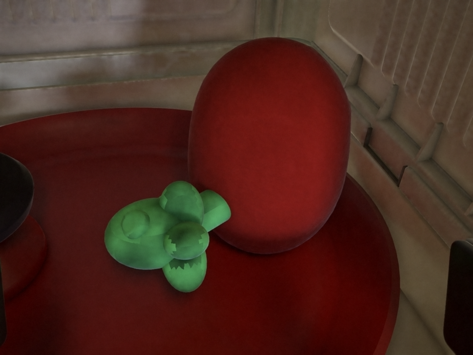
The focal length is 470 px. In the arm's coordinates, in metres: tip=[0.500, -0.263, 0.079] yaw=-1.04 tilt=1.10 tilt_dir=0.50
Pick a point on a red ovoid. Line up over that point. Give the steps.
Red ovoid: pixel (282, 134)
Where the gripper would land: below the image
Gap right in the image ≈ 0.021 m
Gap up in the image ≈ 0.081 m
Image right, in the arm's axes = (cos(yaw), sin(yaw)) = (cos(-1.04), sin(-1.04)) = (0.506, -0.862)
Image up, in the arm's axes = (-sin(yaw), cos(yaw)) = (0.862, 0.506)
Move = gap right * image right + gap up * image up = 0.021 * (0.506, -0.862) + 0.081 * (0.862, 0.506) = (0.080, 0.023) m
Goal = tip + move = (0.500, -0.263) + (0.080, 0.023) = (0.580, -0.240) m
Distance to move = sqrt(0.080^2 + 0.023^2) = 0.083 m
Lined up to begin with (within 0.02 m)? 0.083 >= 0.02, so no
